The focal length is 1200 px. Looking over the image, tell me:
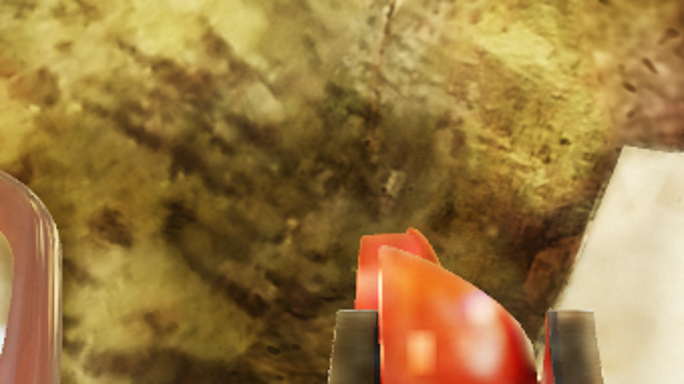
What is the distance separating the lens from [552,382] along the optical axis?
147 millimetres

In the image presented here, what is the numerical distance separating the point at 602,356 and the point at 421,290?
51.3cm

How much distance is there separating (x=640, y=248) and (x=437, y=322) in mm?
468

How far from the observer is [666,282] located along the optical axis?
0.610 meters

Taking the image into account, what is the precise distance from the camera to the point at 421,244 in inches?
8.87

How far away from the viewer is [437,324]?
0.148 metres

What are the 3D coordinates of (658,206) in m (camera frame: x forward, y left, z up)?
(0.578, -0.155, -0.007)

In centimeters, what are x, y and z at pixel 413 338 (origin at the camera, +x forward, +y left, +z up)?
(14.4, -0.9, -1.8)

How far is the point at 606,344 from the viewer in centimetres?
63.3

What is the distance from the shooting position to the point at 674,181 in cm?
56.9

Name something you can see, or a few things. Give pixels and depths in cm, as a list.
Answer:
- paper towel (676, 330): 63.1 cm

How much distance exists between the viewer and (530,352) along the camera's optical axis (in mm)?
161

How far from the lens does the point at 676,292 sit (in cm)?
61.5
